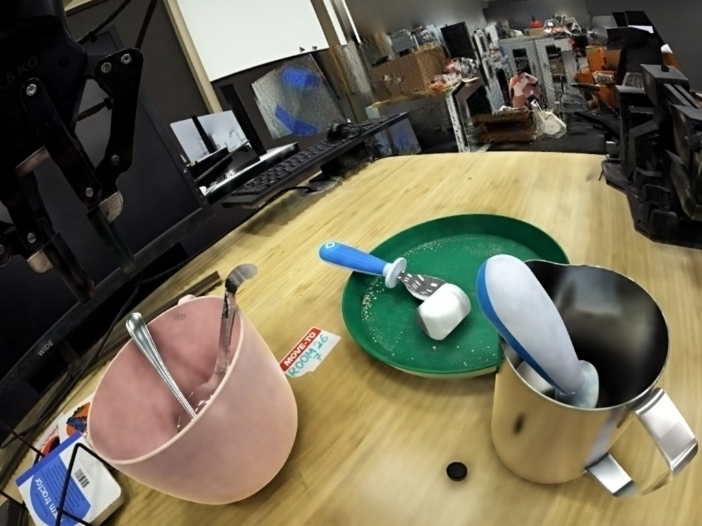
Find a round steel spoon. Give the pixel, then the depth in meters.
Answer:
(137, 320), 0.183 meters

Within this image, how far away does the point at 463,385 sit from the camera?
0.566ft

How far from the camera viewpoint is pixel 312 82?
0.635 meters

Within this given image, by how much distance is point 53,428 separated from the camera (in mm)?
225

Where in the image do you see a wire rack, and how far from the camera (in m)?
[70,466], 0.130 m

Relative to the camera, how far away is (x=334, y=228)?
42.4 cm

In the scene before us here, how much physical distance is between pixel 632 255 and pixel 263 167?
74.3 cm

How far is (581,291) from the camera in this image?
11.3 centimetres

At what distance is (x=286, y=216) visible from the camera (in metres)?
0.540

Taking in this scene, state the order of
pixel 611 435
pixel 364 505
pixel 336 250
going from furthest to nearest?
pixel 336 250 > pixel 364 505 > pixel 611 435

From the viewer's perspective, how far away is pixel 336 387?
0.205 metres

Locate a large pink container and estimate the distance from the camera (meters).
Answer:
(231, 464), 0.116 meters

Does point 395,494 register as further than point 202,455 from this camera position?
Yes

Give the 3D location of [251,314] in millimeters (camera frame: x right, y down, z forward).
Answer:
(-108, 56, 318)

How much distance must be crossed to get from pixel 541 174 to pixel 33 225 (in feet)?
1.623

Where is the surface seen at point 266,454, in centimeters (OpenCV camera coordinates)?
(-4.4, 10.0, 13.4)

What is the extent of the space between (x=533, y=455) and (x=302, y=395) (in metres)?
0.161

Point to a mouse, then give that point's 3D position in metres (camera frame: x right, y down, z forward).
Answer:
(341, 135), at (-0.020, -0.261, 0.591)

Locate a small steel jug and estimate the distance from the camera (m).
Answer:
[631, 344], 0.093 m

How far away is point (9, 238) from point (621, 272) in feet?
1.282

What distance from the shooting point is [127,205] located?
0.376 m

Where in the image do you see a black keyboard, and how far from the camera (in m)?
[284, 177], 0.500 m

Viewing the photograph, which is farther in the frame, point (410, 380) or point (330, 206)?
point (330, 206)
